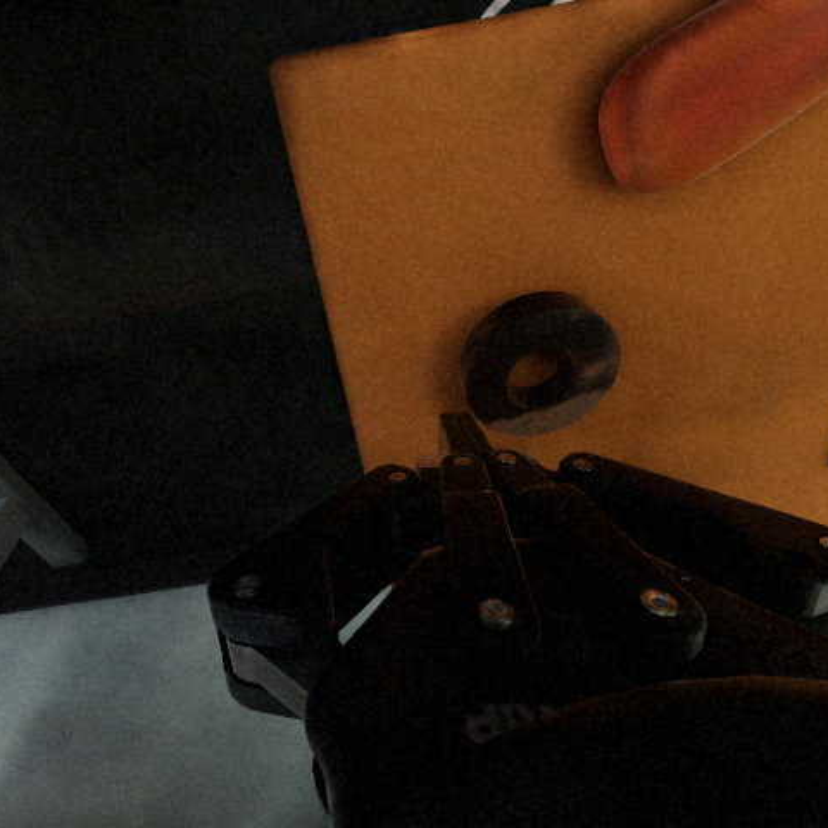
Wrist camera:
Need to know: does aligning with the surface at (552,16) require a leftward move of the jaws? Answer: No.
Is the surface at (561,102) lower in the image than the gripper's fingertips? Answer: No.
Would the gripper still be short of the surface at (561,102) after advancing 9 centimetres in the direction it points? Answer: No.
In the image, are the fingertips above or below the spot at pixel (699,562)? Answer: In the image, the fingertips are above the spot at pixel (699,562).
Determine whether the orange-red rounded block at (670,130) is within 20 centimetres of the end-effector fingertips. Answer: Yes.
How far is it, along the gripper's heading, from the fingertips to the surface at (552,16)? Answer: 3.1 centimetres more.
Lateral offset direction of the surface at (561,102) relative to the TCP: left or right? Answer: Pretty sure it's right.
